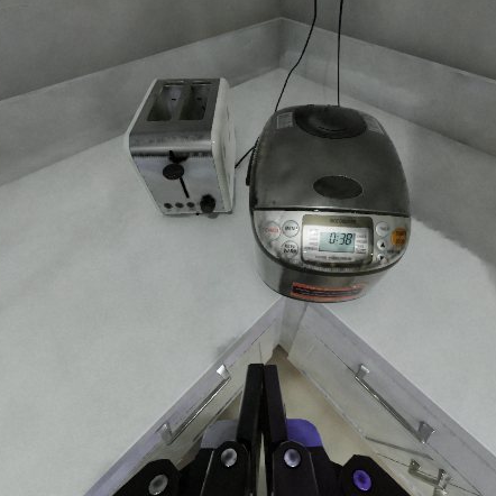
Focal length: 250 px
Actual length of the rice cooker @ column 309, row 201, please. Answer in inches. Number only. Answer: 12.0
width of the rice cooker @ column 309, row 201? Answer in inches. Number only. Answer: 8.3
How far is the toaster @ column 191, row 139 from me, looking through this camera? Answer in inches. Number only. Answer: 15.1
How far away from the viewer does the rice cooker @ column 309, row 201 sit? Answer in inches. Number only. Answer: 11.8
